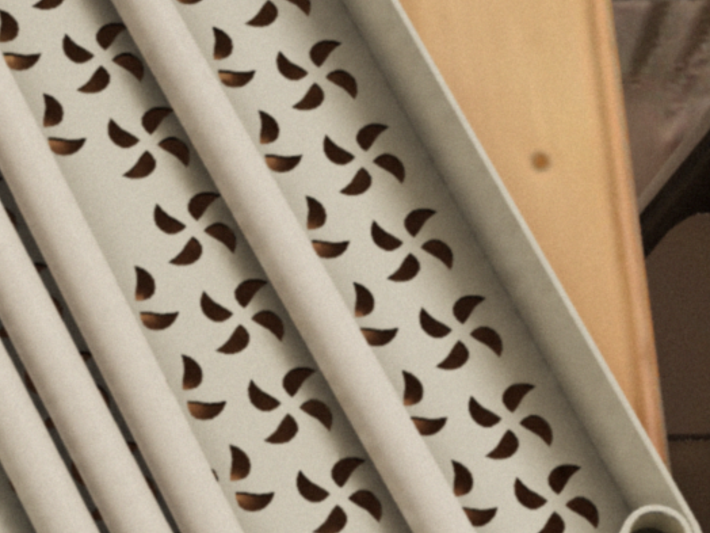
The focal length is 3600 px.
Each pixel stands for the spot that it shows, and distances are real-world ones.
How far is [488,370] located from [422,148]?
58mm

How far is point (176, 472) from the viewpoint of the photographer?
0.791 meters

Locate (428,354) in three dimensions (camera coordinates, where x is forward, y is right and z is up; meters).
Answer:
(0.824, 0.017, -0.020)

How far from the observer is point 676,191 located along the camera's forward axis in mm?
1408

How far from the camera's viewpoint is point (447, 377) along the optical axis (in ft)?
2.697

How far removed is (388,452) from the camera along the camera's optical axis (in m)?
0.800

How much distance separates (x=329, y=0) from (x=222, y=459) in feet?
0.399

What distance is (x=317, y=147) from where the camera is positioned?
84.4 cm

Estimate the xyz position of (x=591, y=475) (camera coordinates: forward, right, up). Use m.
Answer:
(0.816, 0.054, -0.047)

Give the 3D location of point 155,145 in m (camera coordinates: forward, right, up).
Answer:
(0.839, -0.046, 0.028)

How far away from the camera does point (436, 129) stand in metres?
0.838

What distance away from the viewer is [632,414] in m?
0.797

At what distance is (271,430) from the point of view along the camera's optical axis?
0.811 meters

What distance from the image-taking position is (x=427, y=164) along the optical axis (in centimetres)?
84.5
